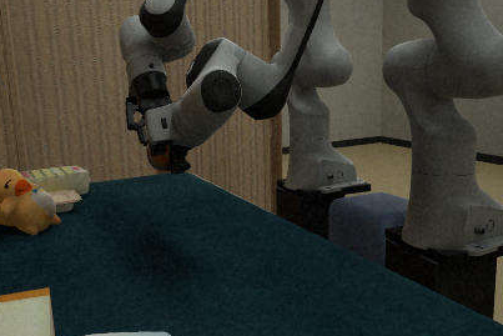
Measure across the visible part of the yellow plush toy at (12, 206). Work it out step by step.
Actual size ≈ 12.7 cm
Endpoints: (8, 225), (21, 174)
Size in pixels = √((21 − 8)² + (225 − 174)²) = 53 px
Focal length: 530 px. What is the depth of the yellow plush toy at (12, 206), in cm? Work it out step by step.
Distance from the camera = focal length × actual size / size in pixels = 530 × 12.7 / 53 = 127.0 cm
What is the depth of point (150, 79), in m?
1.194
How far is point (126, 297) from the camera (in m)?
0.877
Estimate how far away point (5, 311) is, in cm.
69.4
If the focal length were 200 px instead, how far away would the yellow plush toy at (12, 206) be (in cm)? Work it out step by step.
Distance from the camera = focal length × actual size / size in pixels = 200 × 12.7 / 53 = 47.9 cm
